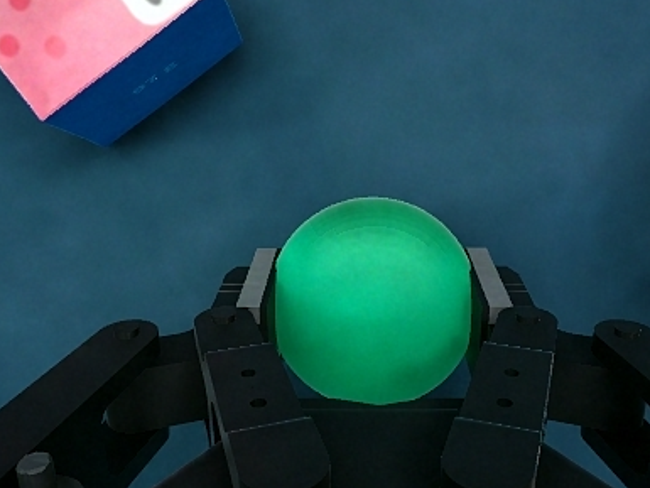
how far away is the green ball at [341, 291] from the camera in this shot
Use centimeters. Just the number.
15.8

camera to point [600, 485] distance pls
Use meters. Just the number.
0.102

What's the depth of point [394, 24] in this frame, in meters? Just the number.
0.216

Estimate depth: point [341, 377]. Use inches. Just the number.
6.4

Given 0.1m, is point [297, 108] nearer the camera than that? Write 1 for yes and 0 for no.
0

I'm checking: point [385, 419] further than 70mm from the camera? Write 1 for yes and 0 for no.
1

